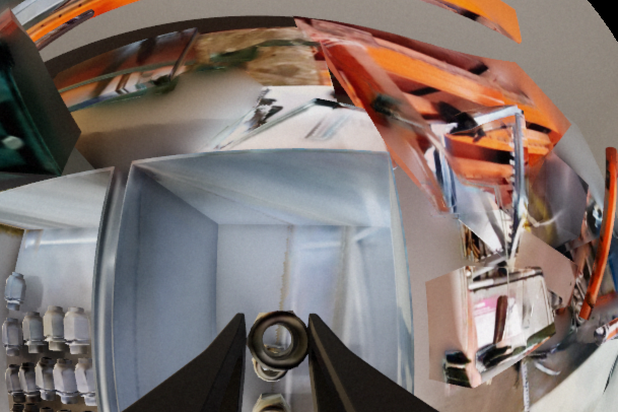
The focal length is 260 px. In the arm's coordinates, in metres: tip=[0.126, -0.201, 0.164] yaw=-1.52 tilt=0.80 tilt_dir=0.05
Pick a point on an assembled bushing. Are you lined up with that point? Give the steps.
Assembled bushing: pixel (12, 327)
Spot straight below the gripper: (275, 326)
Gap right in the picture ≈ -0.301 m
Gap up in the picture ≈ -0.036 m
Picture right, in the arm's axes = (cos(yaw), sin(yaw)) = (cos(-1.52), sin(-1.52)) = (0.051, -0.999)
Picture up, in the arm's axes = (-sin(yaw), cos(yaw)) = (0.999, 0.051)
Move = gap right × picture right + gap up × picture up = -0.301 × (0.051, -0.999) + (-0.036) × (0.999, 0.051) = (-0.051, 0.299) m
New position = tip + move = (0.126, -0.201) + (-0.051, 0.299) = (0.075, 0.098) m
Length of the move = √((-0.051)² + 0.299²) = 0.303 m
Lined up (within 0.02 m)? 0.303 ≥ 0.02, so no
